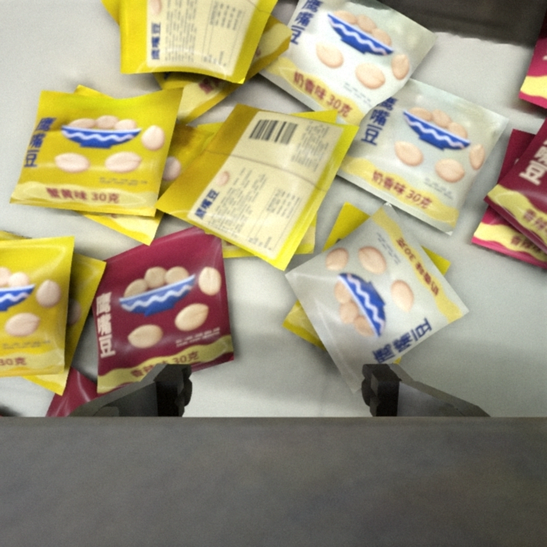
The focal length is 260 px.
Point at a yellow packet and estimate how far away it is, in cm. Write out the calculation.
Location: (263, 191)
Edge pixels: (220, 237), (283, 113)
Apparent size = √((283 − 220)² + (237 − 113)²) = 139 px
Real size ≈ 9.7 cm
Depth = focal length × real size / apparent size = 260 × 9.7 / 139 = 18.1 cm
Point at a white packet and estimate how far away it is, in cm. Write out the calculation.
Location: (371, 276)
Edge pixels: (317, 334), (428, 256)
Apparent size = √((428 − 317)² + (334 − 256)²) = 136 px
Real size ≈ 10.0 cm
Depth = focal length × real size / apparent size = 260 × 10.0 / 136 = 19.1 cm
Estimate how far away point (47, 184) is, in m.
0.18
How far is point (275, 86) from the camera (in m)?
0.21
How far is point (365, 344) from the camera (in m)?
0.18
